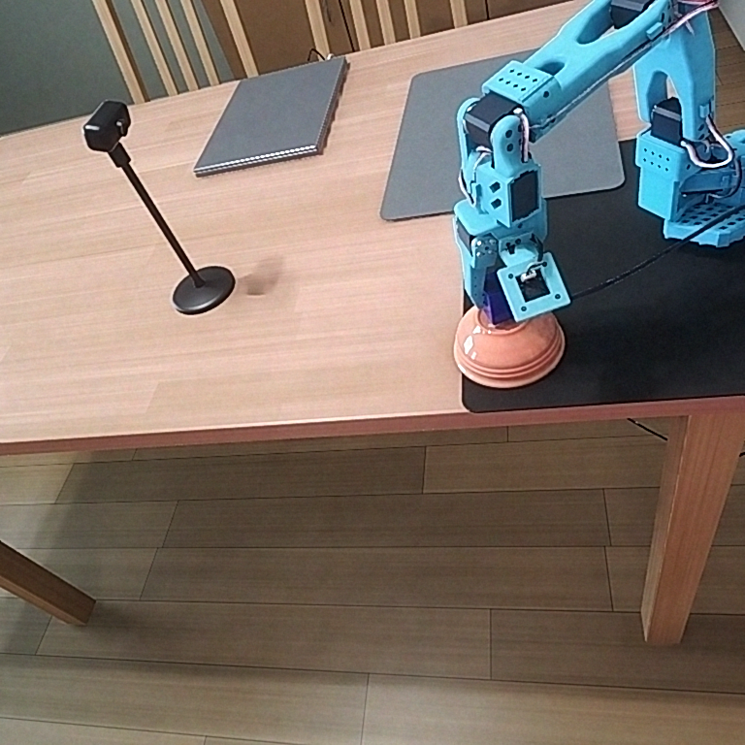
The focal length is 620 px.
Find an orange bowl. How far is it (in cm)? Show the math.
Pixel: (533, 343)
Opposite edges: (455, 344), (563, 352)
Size in pixels = √((563 - 455)² + (352 - 344)²) = 108 px
Physical size ≈ 9.9 cm
Depth = focal length × physical size / size in pixels = 620 × 9.9 / 108 = 56.8 cm
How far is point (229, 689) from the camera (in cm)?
121.0
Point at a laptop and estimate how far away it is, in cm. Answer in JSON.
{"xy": [303, 106], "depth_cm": 102.4}
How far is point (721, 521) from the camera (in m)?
1.168
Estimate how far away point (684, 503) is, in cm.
70.3
